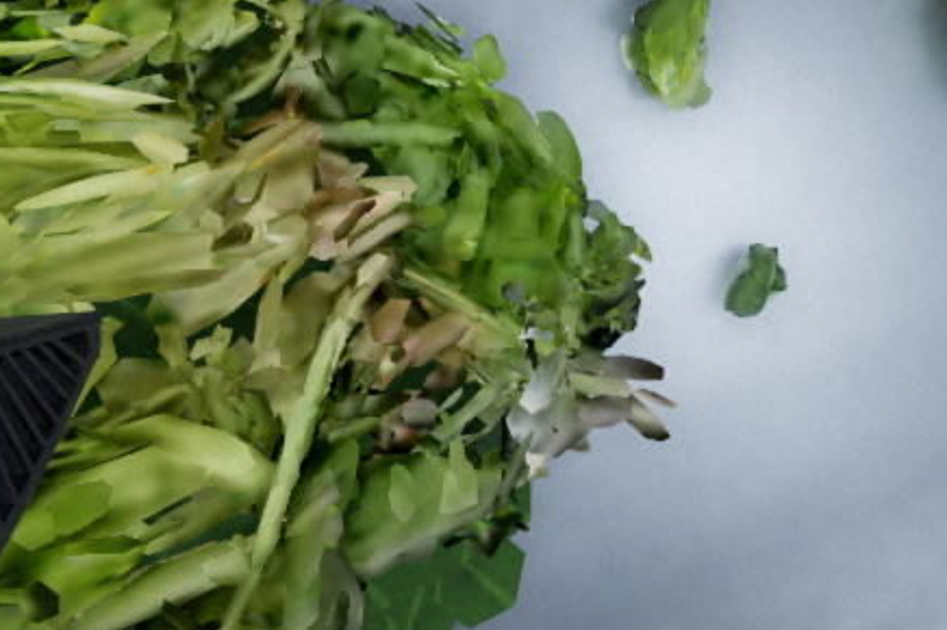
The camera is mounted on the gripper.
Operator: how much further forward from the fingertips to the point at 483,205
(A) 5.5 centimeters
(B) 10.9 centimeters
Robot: (B)
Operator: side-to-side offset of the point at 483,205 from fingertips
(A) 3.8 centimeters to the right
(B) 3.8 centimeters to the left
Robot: (A)
